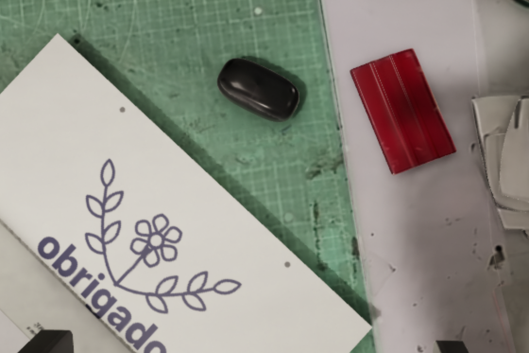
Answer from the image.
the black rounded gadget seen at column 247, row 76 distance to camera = 518 millimetres
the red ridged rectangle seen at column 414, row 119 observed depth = 545 millimetres
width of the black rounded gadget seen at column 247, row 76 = 40 millimetres
